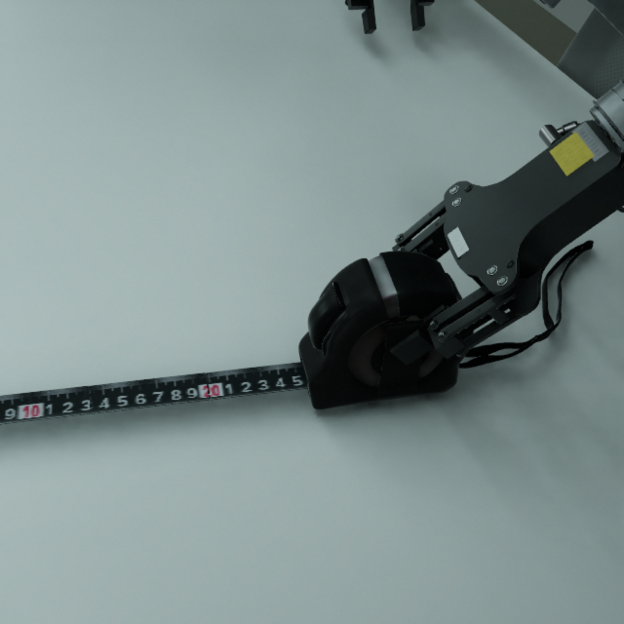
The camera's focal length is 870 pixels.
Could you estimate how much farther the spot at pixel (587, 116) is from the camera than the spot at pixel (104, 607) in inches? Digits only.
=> 13.8
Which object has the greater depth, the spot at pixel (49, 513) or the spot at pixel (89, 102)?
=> spot at pixel (89, 102)
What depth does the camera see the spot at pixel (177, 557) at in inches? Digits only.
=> 17.3
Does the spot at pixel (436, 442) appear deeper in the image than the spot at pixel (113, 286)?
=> No
